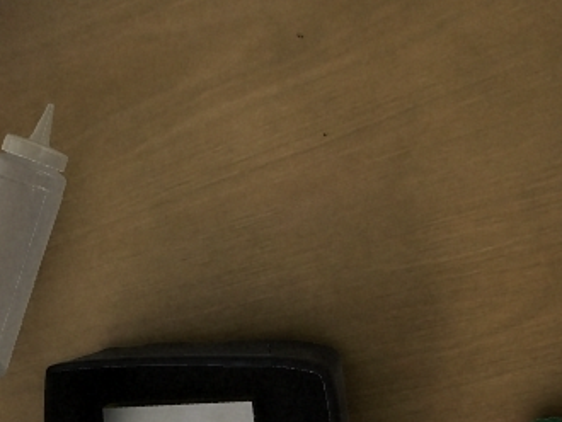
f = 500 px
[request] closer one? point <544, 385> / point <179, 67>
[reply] point <544, 385>
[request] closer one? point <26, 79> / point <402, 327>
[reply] point <402, 327>
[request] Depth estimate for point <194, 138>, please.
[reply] roughly 338 mm
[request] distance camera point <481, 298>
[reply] roughly 301 mm
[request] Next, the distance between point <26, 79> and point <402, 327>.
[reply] roughly 314 mm
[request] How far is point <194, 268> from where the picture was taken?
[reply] roughly 325 mm
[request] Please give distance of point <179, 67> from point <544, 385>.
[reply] roughly 293 mm
